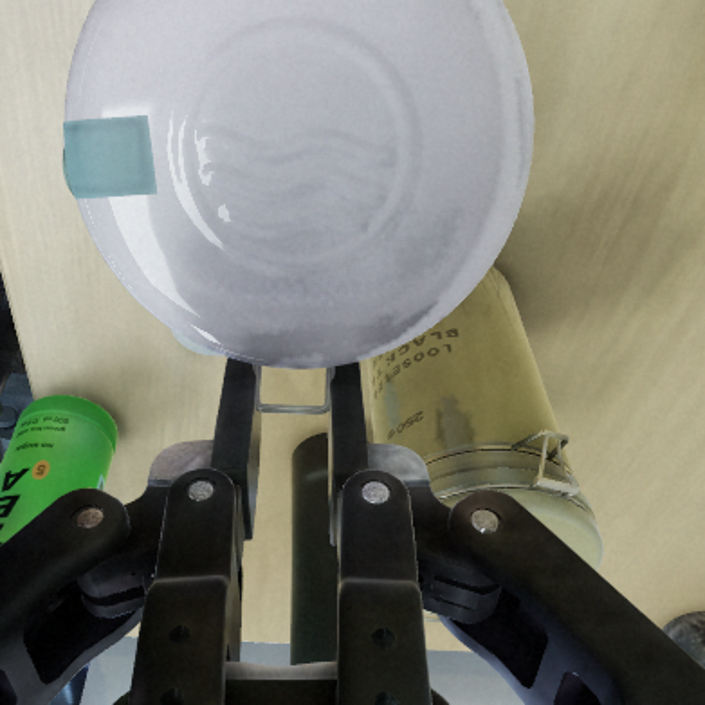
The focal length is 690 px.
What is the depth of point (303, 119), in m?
0.133
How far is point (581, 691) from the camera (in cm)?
11.1
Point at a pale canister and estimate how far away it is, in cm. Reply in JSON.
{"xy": [285, 146], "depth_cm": 13.4}
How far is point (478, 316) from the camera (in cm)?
34.3
